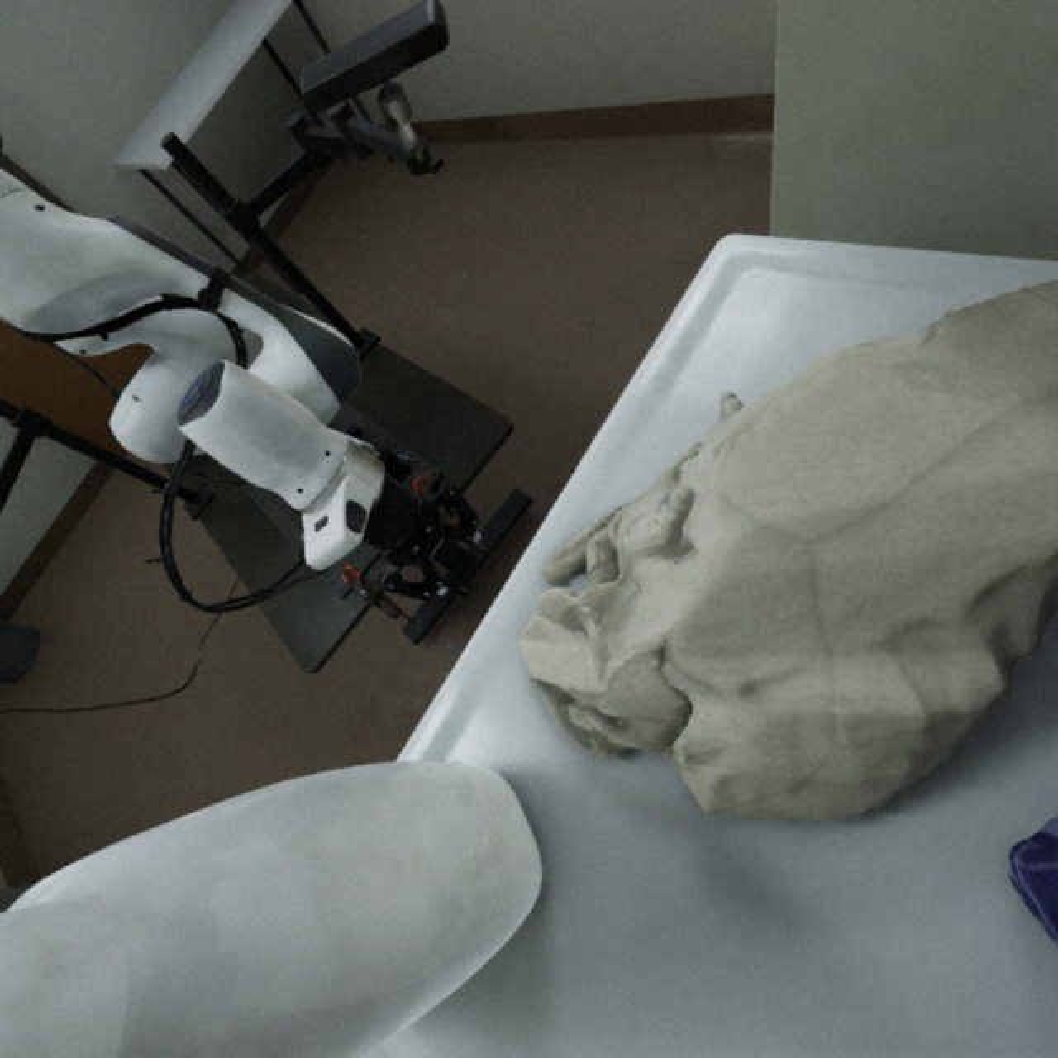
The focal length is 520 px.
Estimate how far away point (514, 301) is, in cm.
214.8
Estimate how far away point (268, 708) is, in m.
1.93
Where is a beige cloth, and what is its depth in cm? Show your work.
Position in the image: (890, 493)
Edge pixels: (811, 367), (1041, 640)
Apparent size = √((1041 − 811)² + (640 − 367)²) = 357 px
Real size ≈ 15.1 cm
Depth = focal length × real size / apparent size = 520 × 15.1 / 357 = 22.0 cm
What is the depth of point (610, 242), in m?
2.04
